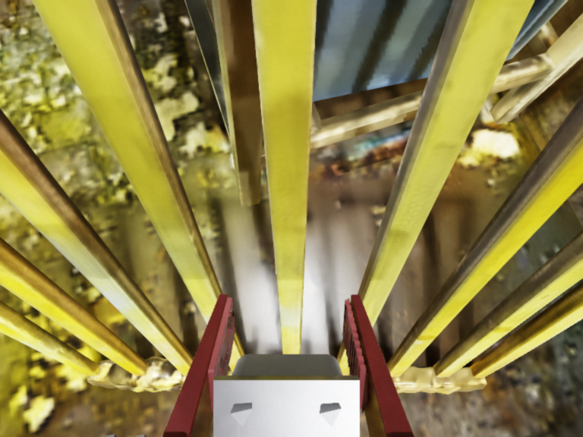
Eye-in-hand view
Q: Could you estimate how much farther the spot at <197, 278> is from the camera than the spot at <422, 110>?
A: About 90 mm
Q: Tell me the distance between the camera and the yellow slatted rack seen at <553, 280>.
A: About 228 mm
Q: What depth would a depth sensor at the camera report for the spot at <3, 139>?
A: About 137 mm
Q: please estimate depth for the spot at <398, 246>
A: About 189 mm
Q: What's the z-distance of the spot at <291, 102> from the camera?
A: About 118 mm
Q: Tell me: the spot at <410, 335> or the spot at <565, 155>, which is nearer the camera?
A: The spot at <565, 155>
